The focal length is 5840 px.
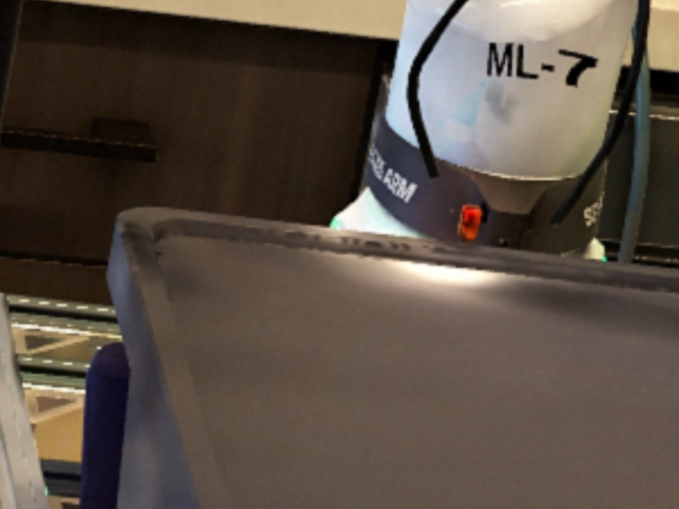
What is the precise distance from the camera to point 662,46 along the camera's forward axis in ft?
11.137

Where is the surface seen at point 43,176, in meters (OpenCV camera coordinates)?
(-0.171, -0.045, 3.381)

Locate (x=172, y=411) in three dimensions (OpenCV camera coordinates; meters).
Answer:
(-0.071, 0.067, 2.498)

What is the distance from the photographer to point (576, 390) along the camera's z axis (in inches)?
103.28

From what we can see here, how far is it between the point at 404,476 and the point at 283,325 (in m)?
0.164

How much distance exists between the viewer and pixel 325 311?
8.726 feet

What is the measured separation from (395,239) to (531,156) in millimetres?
156

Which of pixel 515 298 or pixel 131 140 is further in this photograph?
pixel 131 140

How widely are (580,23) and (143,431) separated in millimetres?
346

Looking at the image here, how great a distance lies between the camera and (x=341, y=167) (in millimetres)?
3410

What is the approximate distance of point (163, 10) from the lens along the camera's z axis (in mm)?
3335

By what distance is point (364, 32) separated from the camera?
11.026ft

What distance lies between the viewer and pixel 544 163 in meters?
2.884

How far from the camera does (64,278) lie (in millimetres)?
3411

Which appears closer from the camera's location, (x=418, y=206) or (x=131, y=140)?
(x=418, y=206)

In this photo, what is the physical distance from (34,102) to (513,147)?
1.813 ft
